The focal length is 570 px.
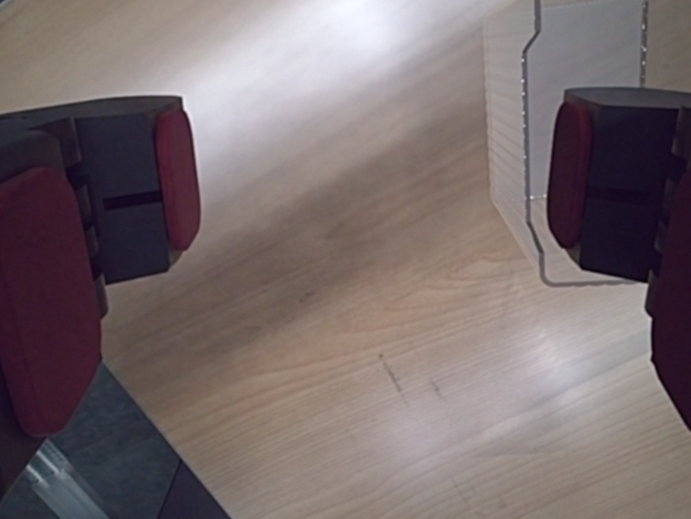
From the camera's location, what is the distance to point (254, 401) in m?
0.355

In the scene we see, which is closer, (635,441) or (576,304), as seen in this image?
(576,304)

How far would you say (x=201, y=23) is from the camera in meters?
0.282

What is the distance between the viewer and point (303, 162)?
0.998 ft

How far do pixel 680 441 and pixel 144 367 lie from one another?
0.338 metres

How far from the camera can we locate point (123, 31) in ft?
0.933

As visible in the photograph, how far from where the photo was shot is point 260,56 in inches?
11.29

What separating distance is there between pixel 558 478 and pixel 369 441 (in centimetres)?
12.6

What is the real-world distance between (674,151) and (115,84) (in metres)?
0.268

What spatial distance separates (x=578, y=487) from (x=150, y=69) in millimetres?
360

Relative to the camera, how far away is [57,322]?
79 mm

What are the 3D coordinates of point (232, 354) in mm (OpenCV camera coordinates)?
(-68, 57, 345)

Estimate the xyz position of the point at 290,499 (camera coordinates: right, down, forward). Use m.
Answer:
(-0.036, 0.160, 0.381)

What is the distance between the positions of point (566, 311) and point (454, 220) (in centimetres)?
8.7

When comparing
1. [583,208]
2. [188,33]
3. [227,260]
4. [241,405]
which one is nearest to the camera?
[583,208]

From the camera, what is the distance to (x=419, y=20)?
279mm

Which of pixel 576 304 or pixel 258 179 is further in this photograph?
pixel 576 304

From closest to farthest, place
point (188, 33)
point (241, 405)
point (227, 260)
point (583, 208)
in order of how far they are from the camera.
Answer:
point (583, 208)
point (188, 33)
point (227, 260)
point (241, 405)

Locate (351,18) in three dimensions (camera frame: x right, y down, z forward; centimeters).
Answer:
(0.3, -11.8, 28.0)

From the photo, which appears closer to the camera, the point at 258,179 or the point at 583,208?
the point at 583,208

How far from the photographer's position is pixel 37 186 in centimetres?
7.5

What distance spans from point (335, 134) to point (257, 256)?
8.2 centimetres

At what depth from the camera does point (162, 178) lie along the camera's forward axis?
13.3cm
